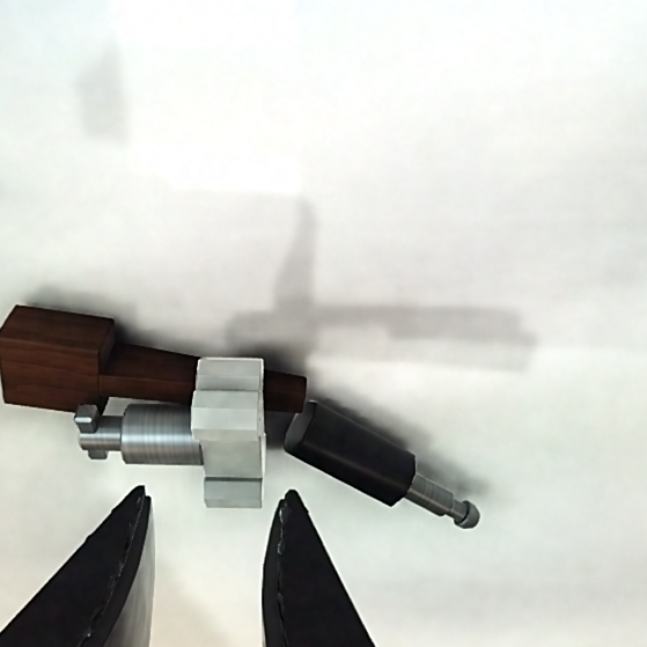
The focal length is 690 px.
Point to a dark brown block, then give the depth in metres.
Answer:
[90,366], 0.131 metres

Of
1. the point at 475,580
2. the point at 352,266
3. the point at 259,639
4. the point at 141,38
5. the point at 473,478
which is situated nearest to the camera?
the point at 141,38

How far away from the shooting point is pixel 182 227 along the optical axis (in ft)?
0.408

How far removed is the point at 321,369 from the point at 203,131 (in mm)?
54

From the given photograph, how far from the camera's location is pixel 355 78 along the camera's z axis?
10.6 cm

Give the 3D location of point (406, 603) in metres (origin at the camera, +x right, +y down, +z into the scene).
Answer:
(0.022, 0.075, 0.187)

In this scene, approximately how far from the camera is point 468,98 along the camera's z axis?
0.350 ft

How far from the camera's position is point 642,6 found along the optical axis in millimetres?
97

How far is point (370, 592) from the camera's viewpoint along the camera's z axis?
0.186 m

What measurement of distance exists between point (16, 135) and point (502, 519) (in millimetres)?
131

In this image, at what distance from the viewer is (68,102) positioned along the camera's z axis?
4.42 inches

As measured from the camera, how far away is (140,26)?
104mm

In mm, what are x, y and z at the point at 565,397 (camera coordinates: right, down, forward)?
(49, 15, 140)

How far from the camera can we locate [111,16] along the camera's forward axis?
0.340 feet

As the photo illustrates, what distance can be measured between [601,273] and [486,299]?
0.066 ft

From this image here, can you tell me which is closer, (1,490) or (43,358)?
(43,358)

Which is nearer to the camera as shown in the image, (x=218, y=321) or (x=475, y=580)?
(x=218, y=321)
